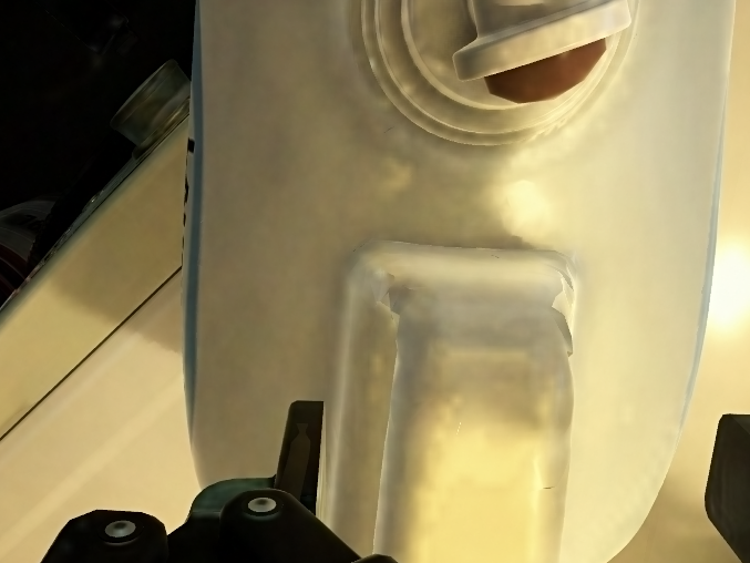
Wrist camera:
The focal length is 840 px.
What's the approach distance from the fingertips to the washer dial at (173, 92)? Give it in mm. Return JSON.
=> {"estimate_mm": 309}
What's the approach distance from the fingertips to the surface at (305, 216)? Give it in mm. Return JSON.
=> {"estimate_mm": 57}
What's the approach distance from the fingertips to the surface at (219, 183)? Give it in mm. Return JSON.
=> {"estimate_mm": 75}
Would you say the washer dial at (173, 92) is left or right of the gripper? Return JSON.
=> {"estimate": "left"}
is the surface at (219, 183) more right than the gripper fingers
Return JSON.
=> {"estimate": false}
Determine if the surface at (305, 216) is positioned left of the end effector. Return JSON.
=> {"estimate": true}
